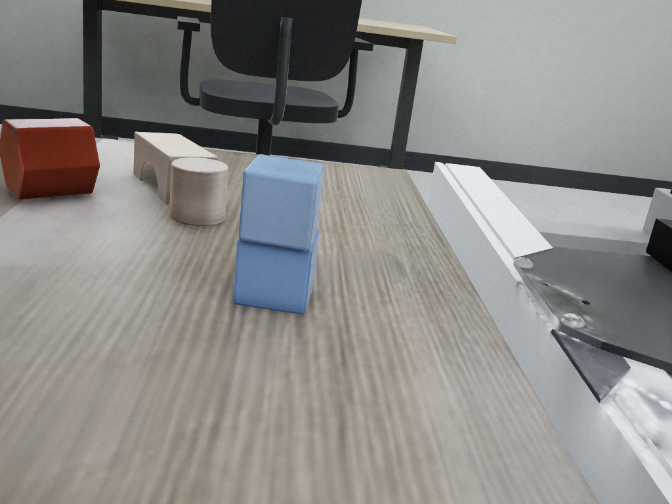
Query: Check: the surface at x=300, y=16 nearer than 200 in to camera? Return a boolean.
Result: true
Query: depth of the red hexagonal block at pixel x=62, y=147
In inches, please. A rough figure will do.
Result: about 14 in
Query: What is the distance between the blue block at pixel x=294, y=207 and the surface at x=598, y=229, measured point to point (inches)? A rough figure will do.
Result: about 17 in
Query: In this image, which is closer: the short wooden cylinder at pixel x=190, y=191 or the surface at x=623, y=374?
Result: the surface at x=623, y=374
Query: How far back from the lens is the blue block at pixel x=294, y=207 (inches)? A rough figure will do.
Result: about 10 in
Query: Give the depth of the surface at x=242, y=54 relative to the camera. In inches, please. A rough figure will do.
Result: about 84 in
Query: Range to the surface at x=593, y=258 (inches)? A rough figure will do.
Result: about 15 in
Query: Where along the depth axis is the surface at x=315, y=445, counting from the camera (inches)? A rough figure will do.
Result: about 8 in
